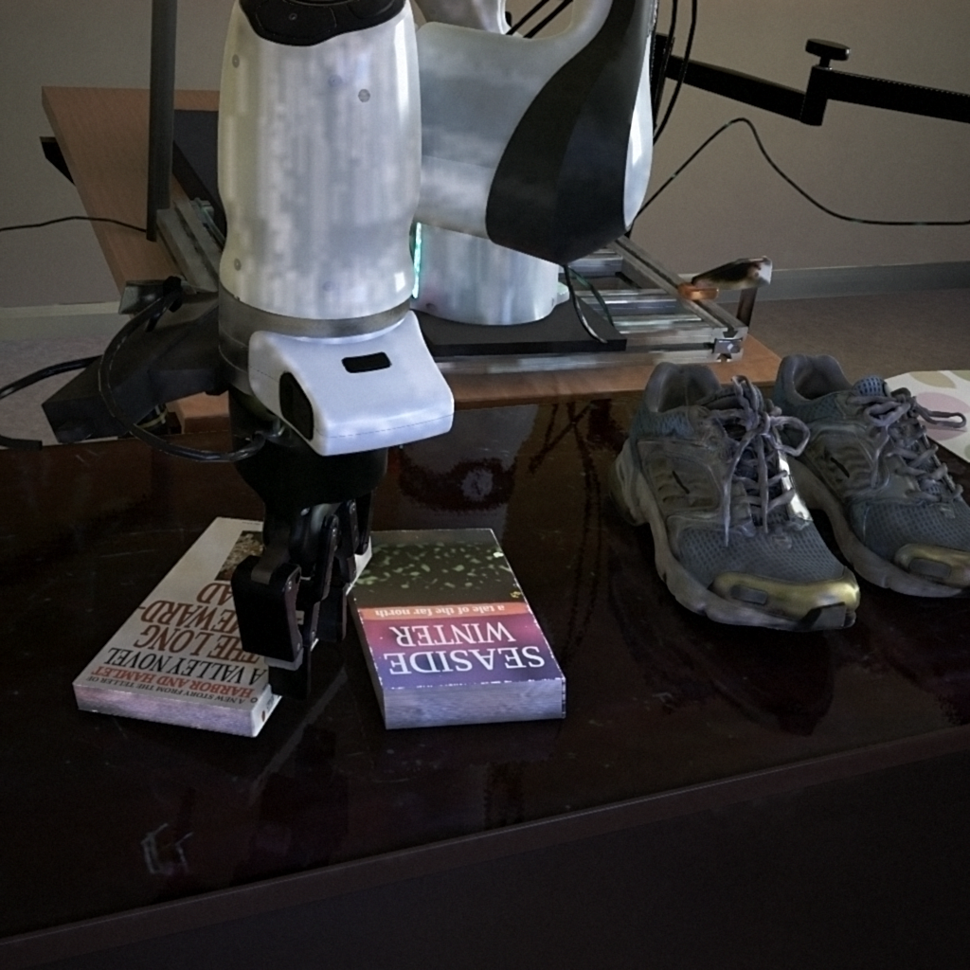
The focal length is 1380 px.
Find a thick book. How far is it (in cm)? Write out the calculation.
Position in the image: (410, 613)
Opposite edges: (356, 632), (536, 620)
Apparent span = sqrt((536 - 356)**2 + (632 - 620)**2) = 180 px
Physical span ~ 10.7 cm
Depth = focal length * physical span / apparent span = 1380 * 10.7 / 180 = 82.0 cm
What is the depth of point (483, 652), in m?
0.792
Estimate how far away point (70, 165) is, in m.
1.753
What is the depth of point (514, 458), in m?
1.090
